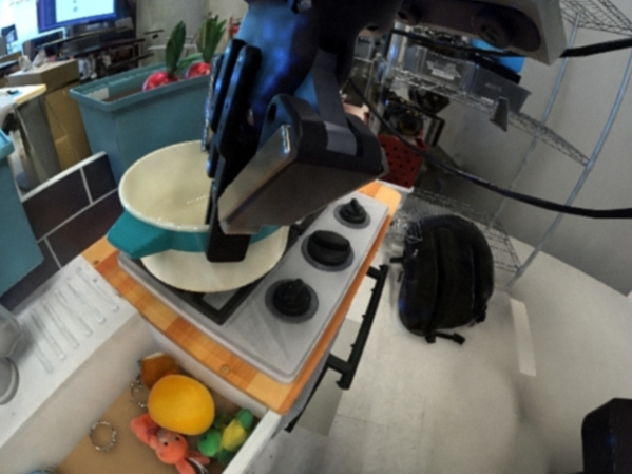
camera-to-yellow-orange fruit at <180, 412> distance:
7.9 inches
true distance the backpack at <445, 299> to the yellow-orange fruit at <180, 412>:
35.8 inches
viewer distance to the backpack at <445, 299>:
36.2 inches
far object the stove knob at <286, 301> vs the spot at pixel <228, 54>:
the stove knob at <286, 301>
the spot at pixel <155, 70> distance to camera:
11.6 inches
point-to-point distance the spot at pixel <577, 376>–the stove knob at <286, 301>:
60.1 inches
